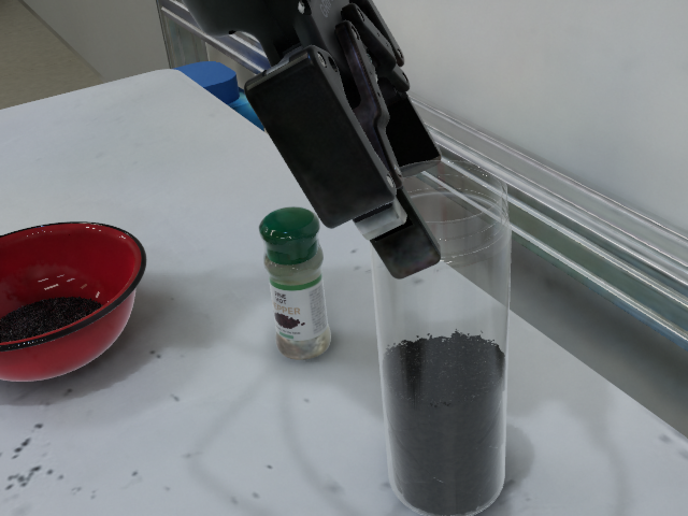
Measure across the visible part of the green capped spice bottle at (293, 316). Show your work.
Real span ≈ 3.5 cm
Endpoints: (274, 319), (326, 312)
Apparent span = √((326 - 274)² + (319 - 312)²) = 52 px
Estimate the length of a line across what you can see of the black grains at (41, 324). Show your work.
Real span ≈ 3.2 cm
Endpoints: (22, 328), (67, 320)
Apparent span = √((67 - 22)² + (328 - 320)²) = 46 px
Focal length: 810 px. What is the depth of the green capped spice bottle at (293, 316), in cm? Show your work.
Distance from the camera = focal length · real span / apparent span = 810 · 3.5 / 52 = 54.5 cm
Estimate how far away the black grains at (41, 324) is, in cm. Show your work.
Distance from the camera = focal length · real span / apparent span = 810 · 3.2 / 46 = 56.3 cm
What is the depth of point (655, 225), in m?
0.679
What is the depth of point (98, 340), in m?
0.538
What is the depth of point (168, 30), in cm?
161.8
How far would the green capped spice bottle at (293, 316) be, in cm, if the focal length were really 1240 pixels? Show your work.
Distance from the camera = focal length · real span / apparent span = 1240 · 3.5 / 52 = 83.5 cm
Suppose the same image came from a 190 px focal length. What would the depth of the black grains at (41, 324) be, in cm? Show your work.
Distance from the camera = focal length · real span / apparent span = 190 · 3.2 / 46 = 13.2 cm
